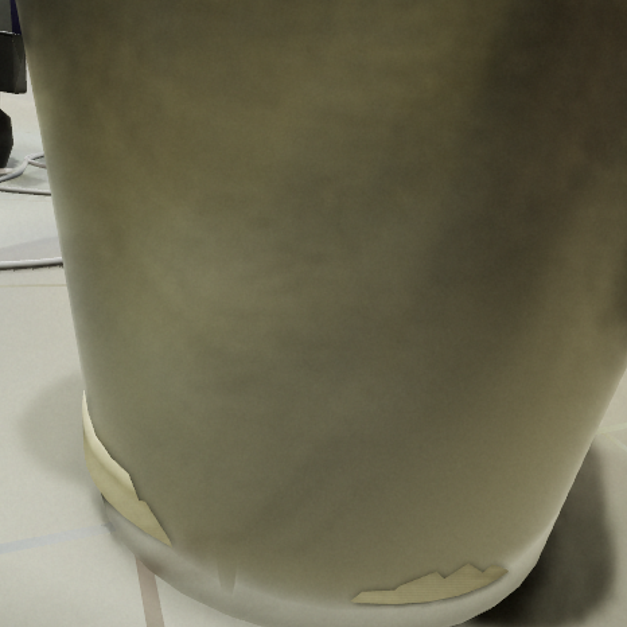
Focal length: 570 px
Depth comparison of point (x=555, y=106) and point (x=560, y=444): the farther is point (x=560, y=444).
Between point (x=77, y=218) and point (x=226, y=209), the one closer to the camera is point (x=226, y=209).
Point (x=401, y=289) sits 0.10 metres from the camera.
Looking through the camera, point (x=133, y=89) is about 0.11 metres away.
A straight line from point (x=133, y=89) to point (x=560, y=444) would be 0.12 metres long.
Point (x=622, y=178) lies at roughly 0.09 metres from the camera.
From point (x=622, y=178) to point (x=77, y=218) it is 0.11 metres.
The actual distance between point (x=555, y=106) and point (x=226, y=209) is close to 0.06 metres.
